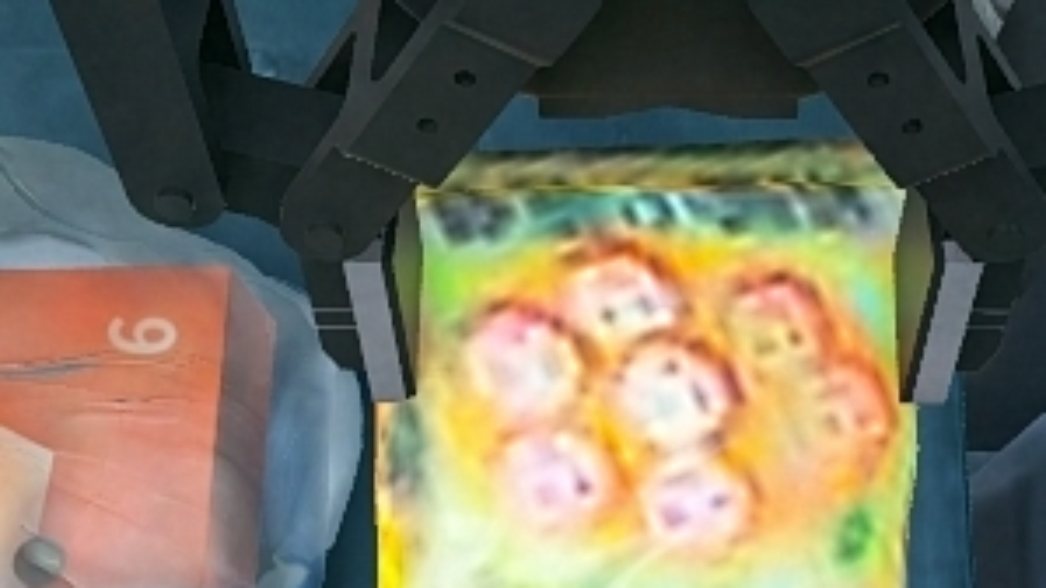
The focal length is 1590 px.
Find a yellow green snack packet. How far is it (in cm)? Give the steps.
Pixel: (697, 586)
Endpoints: (377, 540), (909, 521)
Size in pixels = sqrt((909 - 377)**2 + (540 - 521)**2) = 532 px
Actual size ~ 7.8 cm
Depth = focal length * actual size / size in pixels = 1590 * 7.8 / 532 = 23.3 cm
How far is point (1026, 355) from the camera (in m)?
0.766
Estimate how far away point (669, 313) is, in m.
0.237
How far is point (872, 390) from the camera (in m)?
0.239
